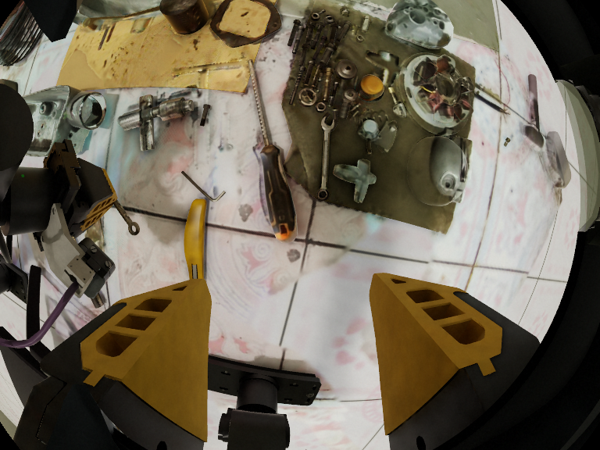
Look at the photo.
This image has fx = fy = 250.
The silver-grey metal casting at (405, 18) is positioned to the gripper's right.
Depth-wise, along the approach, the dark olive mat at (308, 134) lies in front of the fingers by 229 mm.
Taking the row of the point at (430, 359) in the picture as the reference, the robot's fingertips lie above it.
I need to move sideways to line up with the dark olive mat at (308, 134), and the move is 25 mm to the right.
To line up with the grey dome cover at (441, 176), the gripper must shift right.
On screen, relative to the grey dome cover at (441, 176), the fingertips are lower.
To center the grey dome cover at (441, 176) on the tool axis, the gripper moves 184 mm to the right and 16 mm down.
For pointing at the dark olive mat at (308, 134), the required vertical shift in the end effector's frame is up.
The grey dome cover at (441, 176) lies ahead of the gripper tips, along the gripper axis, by 178 mm.
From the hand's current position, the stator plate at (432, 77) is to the right.
